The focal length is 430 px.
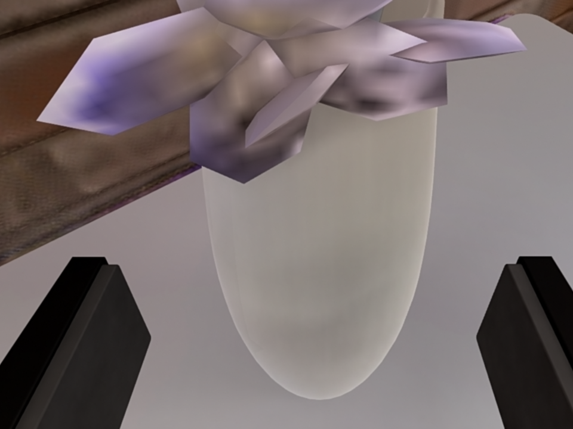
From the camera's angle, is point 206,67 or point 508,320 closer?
point 206,67

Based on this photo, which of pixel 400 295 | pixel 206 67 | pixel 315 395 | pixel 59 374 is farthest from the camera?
pixel 315 395

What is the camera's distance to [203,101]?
32 mm

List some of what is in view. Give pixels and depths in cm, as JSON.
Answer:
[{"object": "tall white vase", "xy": [317, 254], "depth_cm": 9.6}]

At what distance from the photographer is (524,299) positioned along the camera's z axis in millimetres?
76

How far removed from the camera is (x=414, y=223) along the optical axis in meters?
0.104

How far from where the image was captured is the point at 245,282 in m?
0.116

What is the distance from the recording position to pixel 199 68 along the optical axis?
0.027 m

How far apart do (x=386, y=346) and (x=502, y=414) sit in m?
0.073

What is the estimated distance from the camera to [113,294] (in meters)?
0.088

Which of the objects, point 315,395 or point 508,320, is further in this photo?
point 315,395

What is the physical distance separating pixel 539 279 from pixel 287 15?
0.254 ft

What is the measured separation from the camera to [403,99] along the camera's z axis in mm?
33

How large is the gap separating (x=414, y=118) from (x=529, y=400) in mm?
55

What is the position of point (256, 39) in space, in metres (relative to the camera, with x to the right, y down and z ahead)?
(-0.002, -0.012, 0.029)

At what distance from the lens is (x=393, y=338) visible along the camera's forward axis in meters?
0.158

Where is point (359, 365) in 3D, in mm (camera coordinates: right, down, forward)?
(27, 56, 156)

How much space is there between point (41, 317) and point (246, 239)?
1.65 inches
